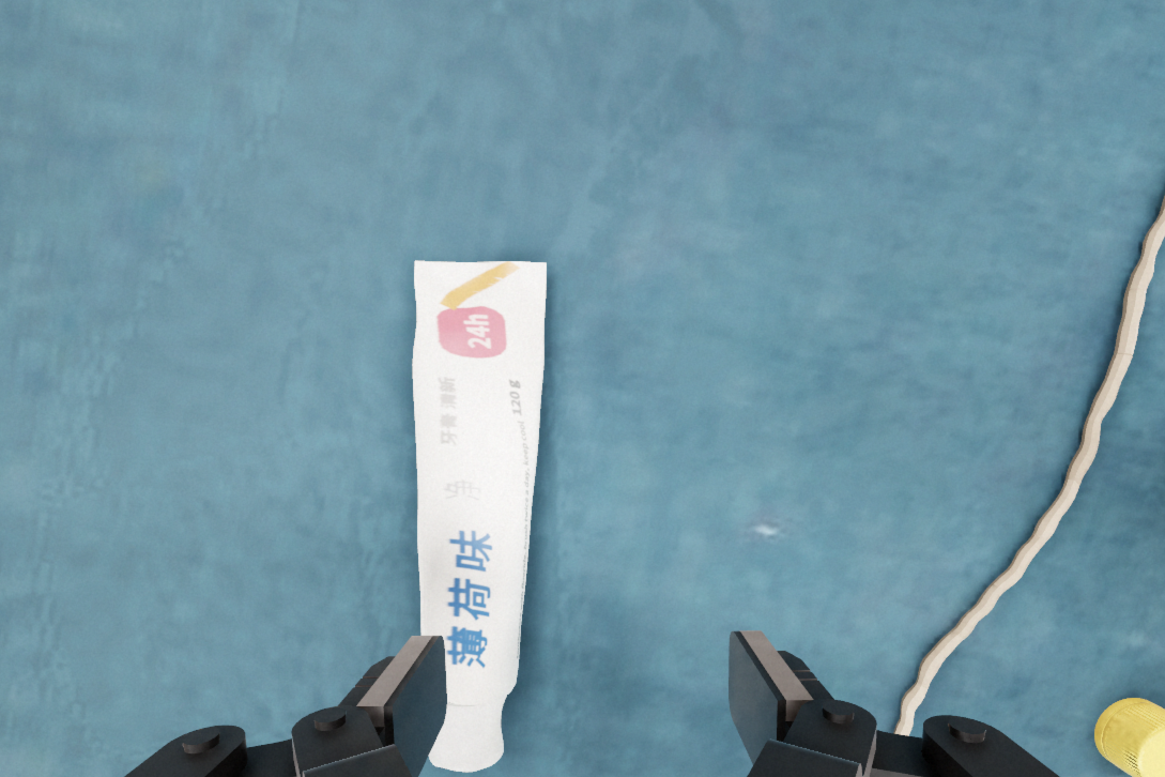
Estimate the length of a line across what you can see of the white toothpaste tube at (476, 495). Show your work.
Physical size ≈ 16.0 cm
Opposite edges: (474, 705), (480, 262)
Apparent size = √((480 - 474)² + (705 - 262)²) = 443 px
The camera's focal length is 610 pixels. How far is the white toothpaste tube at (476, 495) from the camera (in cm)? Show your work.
Distance = focal length × physical size / apparent size = 610 × 16.0 / 443 = 22.0 cm
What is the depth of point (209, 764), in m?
0.09
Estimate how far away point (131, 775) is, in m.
0.09
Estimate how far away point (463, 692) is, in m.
0.21
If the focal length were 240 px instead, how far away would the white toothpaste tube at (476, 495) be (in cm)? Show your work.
Distance = focal length × physical size / apparent size = 240 × 16.0 / 443 = 8.7 cm
